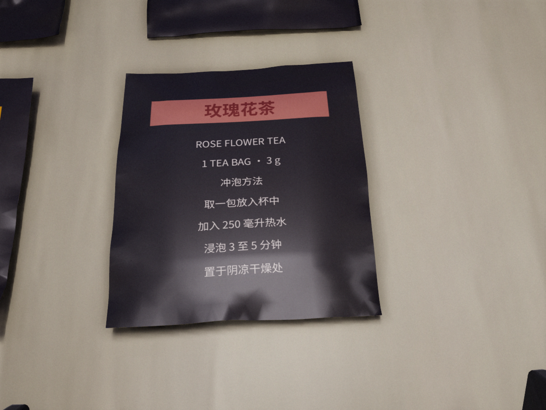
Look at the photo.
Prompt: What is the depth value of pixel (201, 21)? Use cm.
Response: 23.1 centimeters

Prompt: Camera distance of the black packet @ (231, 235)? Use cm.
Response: 18.7 centimeters

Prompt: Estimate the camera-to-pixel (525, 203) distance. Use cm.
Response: 19.9 centimeters

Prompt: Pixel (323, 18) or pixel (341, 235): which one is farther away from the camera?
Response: pixel (323, 18)

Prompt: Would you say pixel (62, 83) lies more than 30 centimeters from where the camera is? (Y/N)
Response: N

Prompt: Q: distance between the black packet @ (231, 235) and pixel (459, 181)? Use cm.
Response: 7.8 centimeters

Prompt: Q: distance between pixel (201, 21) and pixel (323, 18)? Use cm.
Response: 4.6 centimeters

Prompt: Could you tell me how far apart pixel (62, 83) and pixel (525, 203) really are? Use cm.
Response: 16.7 centimeters

